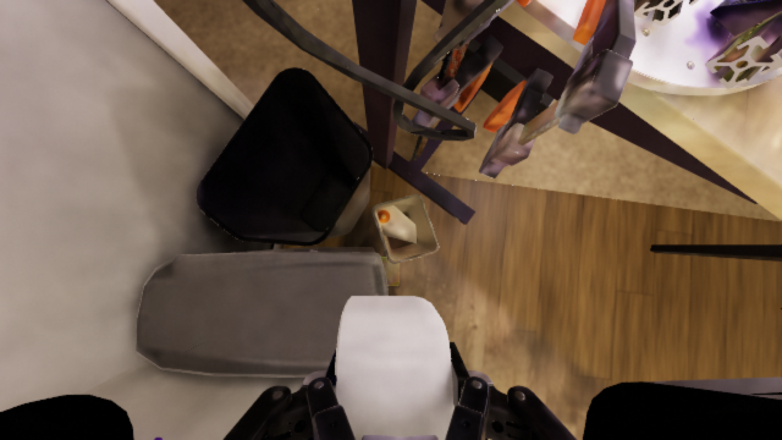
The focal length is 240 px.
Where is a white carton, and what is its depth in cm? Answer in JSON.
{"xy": [402, 229], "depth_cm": 82.4}
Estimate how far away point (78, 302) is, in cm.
35.8
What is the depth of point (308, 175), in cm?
93.9
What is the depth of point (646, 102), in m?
0.186
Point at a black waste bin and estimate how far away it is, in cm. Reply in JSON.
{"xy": [253, 196], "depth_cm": 70.3}
